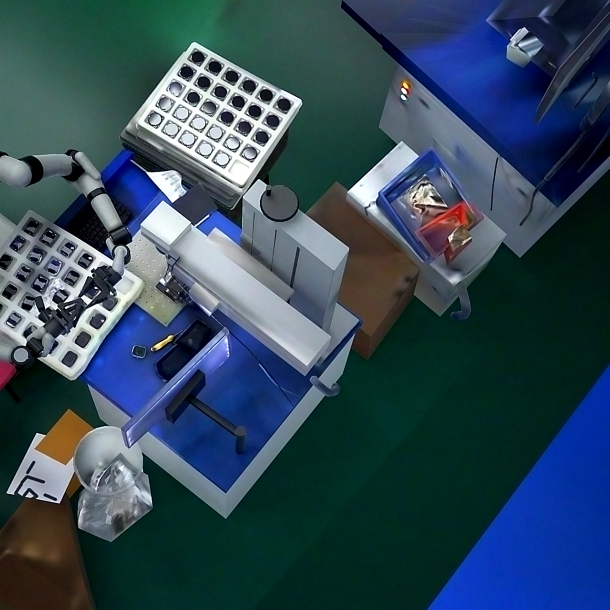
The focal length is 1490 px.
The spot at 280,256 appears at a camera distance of 434 centimetres.
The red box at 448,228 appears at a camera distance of 531 centimetres.
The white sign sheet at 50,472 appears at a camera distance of 502 centimetres.
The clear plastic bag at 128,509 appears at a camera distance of 486 centimetres.
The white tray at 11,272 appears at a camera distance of 487 centimetres.
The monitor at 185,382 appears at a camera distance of 454 centimetres.
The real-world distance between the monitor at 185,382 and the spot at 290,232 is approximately 69 centimetres.
